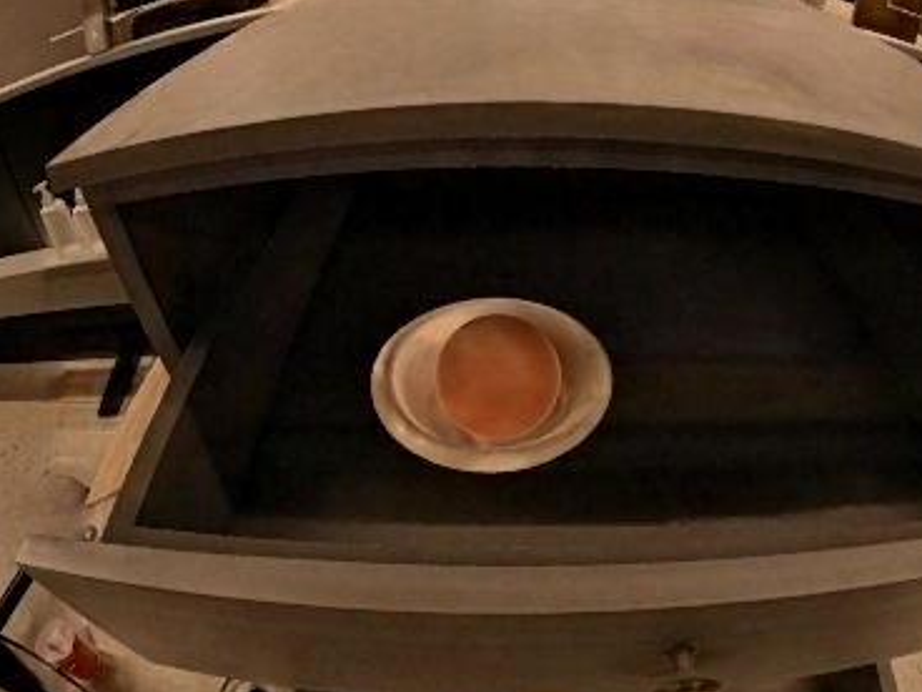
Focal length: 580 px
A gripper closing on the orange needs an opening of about 7.4 cm.
